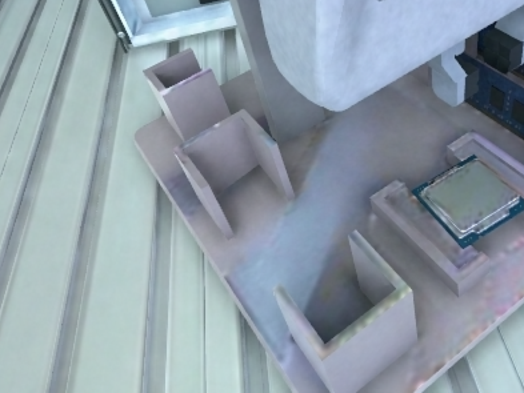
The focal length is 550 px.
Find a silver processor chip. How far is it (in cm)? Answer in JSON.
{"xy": [486, 197], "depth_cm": 23.7}
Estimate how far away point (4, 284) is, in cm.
28.1
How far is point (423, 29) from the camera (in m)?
0.207
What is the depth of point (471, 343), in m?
0.208
